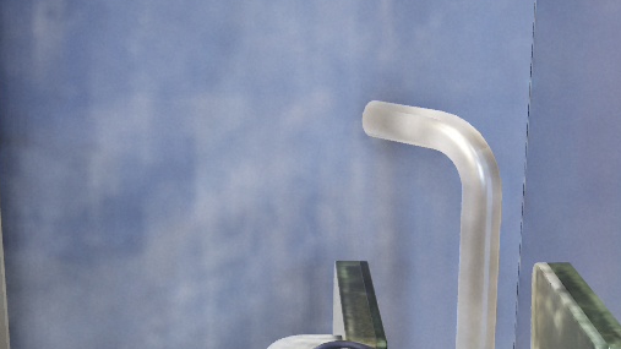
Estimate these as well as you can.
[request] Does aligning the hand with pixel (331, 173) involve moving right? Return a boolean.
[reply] False
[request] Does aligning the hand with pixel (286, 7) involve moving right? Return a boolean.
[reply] False
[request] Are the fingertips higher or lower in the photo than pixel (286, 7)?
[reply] In the photo, the fingertips appear lower than pixel (286, 7).
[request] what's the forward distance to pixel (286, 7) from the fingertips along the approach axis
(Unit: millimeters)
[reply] That'd be 5 mm.
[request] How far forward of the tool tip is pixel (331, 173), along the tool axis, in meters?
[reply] Looks like 0.013 m.
